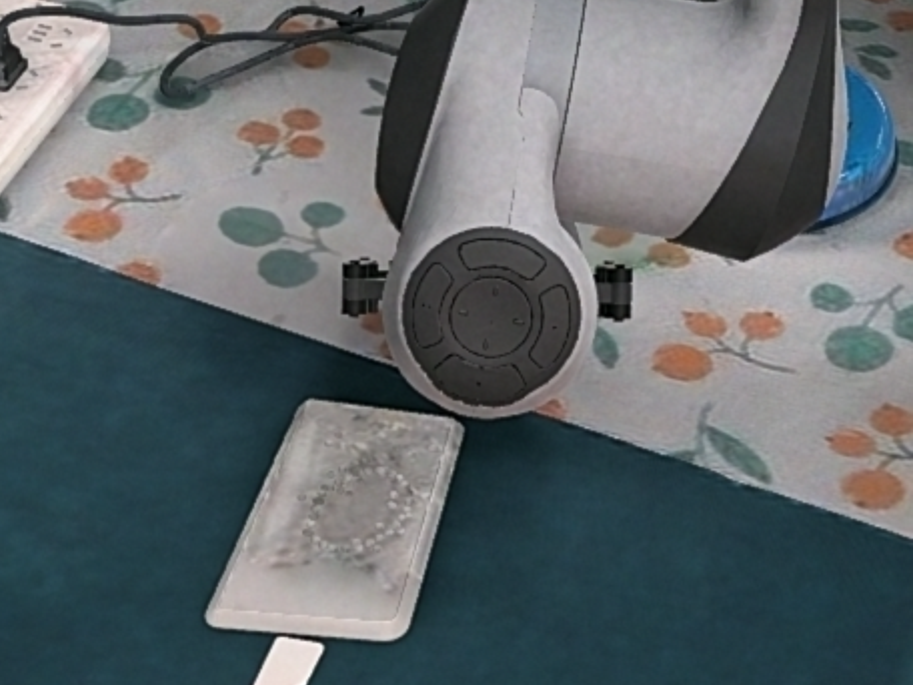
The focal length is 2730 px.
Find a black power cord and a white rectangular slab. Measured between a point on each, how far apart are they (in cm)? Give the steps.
Black power cord: at (385, 23), depth ≈ 158.9 cm
White rectangular slab: at (341, 533), depth ≈ 131.1 cm
Gap across the image ≈ 29.4 cm
Depth gap = 158.9 − 131.1 = 27.8 cm
Total distance = √(gap across the image² + depth gap²) = √(29.4² + 27.8²) = 40.5 cm
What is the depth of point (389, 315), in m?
1.071
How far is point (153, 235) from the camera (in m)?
1.482
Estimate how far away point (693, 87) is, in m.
1.061
